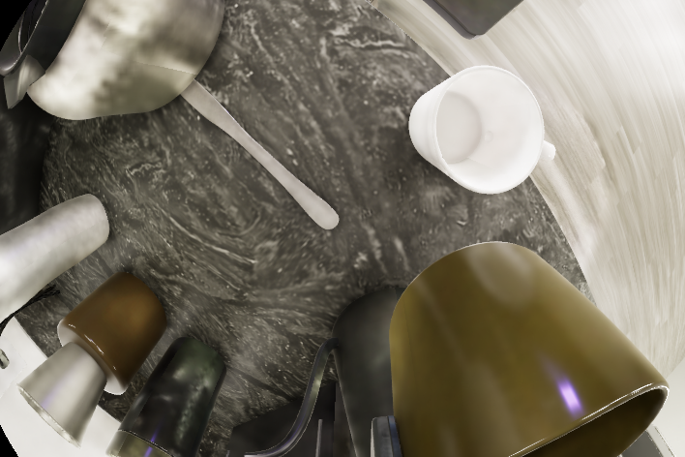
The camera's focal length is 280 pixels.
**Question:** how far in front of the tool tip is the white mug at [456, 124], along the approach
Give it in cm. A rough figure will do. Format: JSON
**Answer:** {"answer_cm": 14}

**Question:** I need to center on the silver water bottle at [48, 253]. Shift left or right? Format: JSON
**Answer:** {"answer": "left"}

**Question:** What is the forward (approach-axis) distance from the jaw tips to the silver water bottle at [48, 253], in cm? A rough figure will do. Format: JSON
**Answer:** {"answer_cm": 7}

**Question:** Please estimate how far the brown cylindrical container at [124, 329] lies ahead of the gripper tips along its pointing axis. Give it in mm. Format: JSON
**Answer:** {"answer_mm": 125}

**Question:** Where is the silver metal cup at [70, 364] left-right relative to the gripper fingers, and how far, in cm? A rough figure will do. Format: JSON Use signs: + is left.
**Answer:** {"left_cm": 29}

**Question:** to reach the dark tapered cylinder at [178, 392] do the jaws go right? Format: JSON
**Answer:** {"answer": false}

